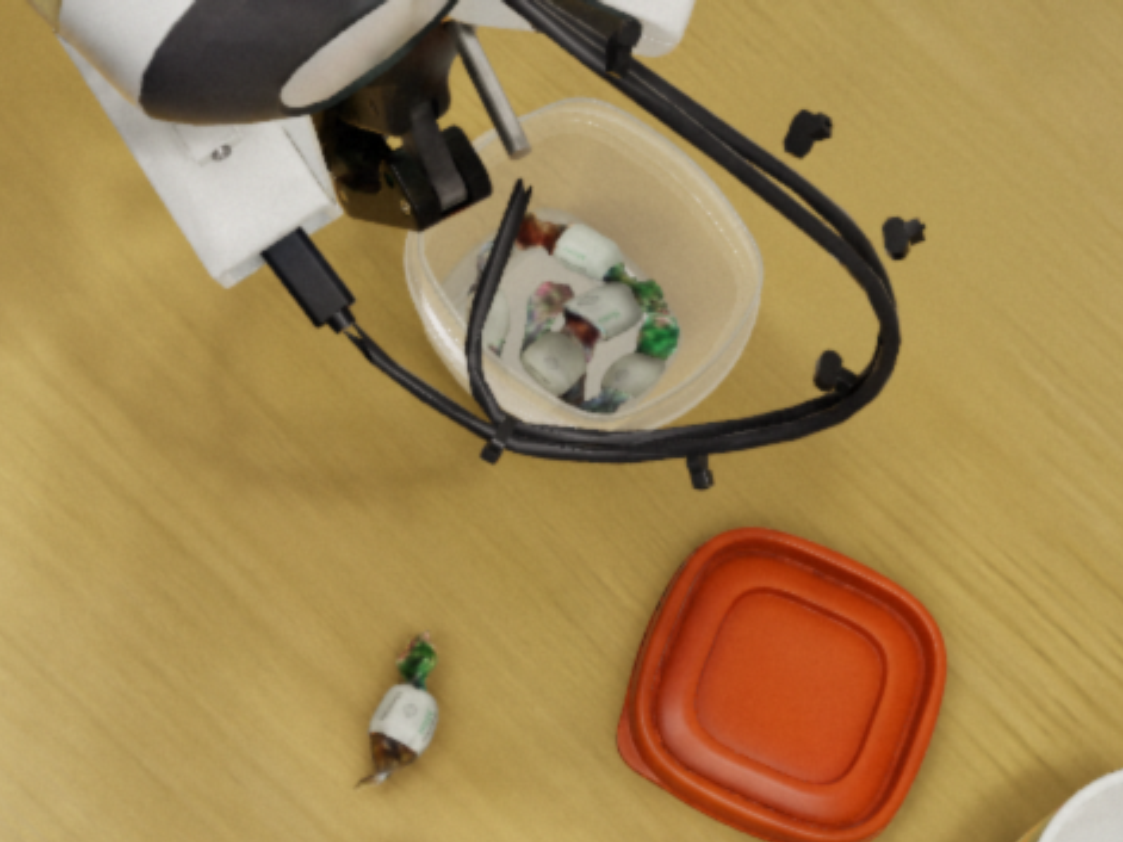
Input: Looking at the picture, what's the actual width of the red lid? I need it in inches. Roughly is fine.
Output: 4
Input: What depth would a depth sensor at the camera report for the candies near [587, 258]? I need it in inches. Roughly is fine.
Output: 45
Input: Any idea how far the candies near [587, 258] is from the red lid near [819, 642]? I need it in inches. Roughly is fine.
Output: 7
